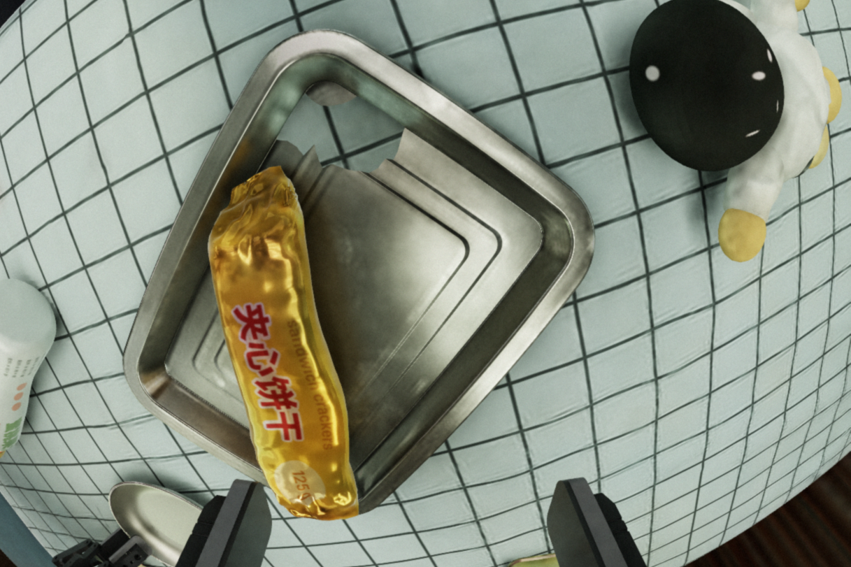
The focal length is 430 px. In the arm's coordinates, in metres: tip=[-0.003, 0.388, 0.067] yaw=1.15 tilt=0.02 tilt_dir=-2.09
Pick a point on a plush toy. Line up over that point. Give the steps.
Plush toy: pixel (771, 129)
Where the gripper would land: (411, 328)
Offset right in the picture ~ 0.156 m
Offset up in the picture ~ 0.111 m
Picture right, in the arm's axes = (cos(yaw), sin(yaw)) = (cos(1.15), sin(1.15)) = (0.408, 0.913)
Picture up, in the arm's axes = (-sin(yaw), cos(yaw)) = (-0.913, 0.408)
Move = offset right * picture right + offset up * picture up = 0.156 * (0.408, 0.913) + 0.111 * (-0.913, 0.408) = (-0.038, 0.188) m
Goal = tip + move = (-0.003, 0.388) + (-0.038, 0.188) = (-0.041, 0.576) m
Length of the move = sqrt((-0.038)**2 + 0.188**2) = 0.192 m
Lined up before the move (within 0.02 m)? 0.192 >= 0.02, so no
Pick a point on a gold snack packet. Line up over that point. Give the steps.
Gold snack packet: pixel (261, 309)
Where the gripper would land: (411, 328)
Offset right in the picture ~ -0.060 m
Offset up in the picture ~ 0.030 m
Picture right, in the arm's axes = (cos(yaw), sin(yaw)) = (cos(1.15), sin(1.15)) = (0.408, 0.913)
Picture up, in the arm's axes = (-sin(yaw), cos(yaw)) = (-0.913, 0.408)
Move = offset right * picture right + offset up * picture up = -0.060 * (0.408, 0.913) + 0.030 * (-0.913, 0.408) = (-0.052, -0.043) m
Goal = tip + move = (-0.003, 0.388) + (-0.052, -0.043) = (-0.055, 0.345) m
Length of the move = sqrt((-0.052)**2 + (-0.043)**2) = 0.067 m
Lined up before the move (within 0.02 m)? 0.067 >= 0.02, so no
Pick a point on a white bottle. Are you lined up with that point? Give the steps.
White bottle: pixel (10, 307)
Where the gripper would land: (411, 328)
Offset right in the picture ~ -0.257 m
Offset up in the picture ~ 0.008 m
Picture right, in the arm's axes = (cos(yaw), sin(yaw)) = (cos(1.15), sin(1.15)) = (0.408, 0.913)
Picture up, in the arm's axes = (-sin(yaw), cos(yaw)) = (-0.913, 0.408)
Move = offset right * picture right + offset up * picture up = -0.257 * (0.408, 0.913) + 0.008 * (-0.913, 0.408) = (-0.112, -0.231) m
Goal = tip + move = (-0.003, 0.388) + (-0.112, -0.231) = (-0.115, 0.157) m
Length of the move = sqrt((-0.112)**2 + (-0.231)**2) = 0.257 m
Lined up (within 0.02 m)? 0.257 >= 0.02, so no
